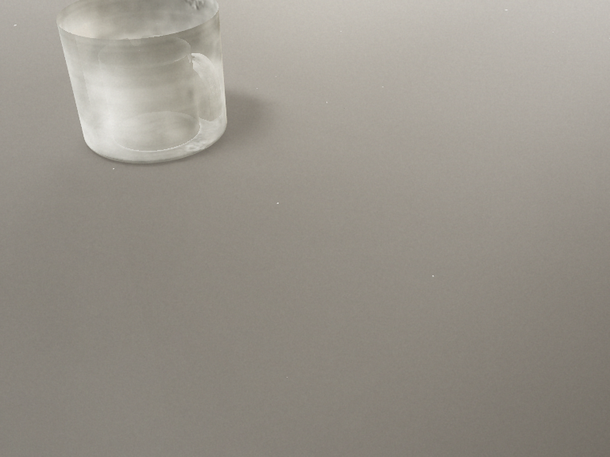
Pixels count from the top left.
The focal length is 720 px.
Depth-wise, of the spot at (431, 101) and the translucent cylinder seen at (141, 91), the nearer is the translucent cylinder seen at (141, 91).
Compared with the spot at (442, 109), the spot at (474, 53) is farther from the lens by 5 cm.
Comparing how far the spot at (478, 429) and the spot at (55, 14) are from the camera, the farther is the spot at (55, 14).
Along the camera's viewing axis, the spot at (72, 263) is 22 cm out.
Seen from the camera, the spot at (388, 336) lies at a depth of 19 cm.
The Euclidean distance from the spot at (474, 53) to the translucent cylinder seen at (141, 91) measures 18 cm.
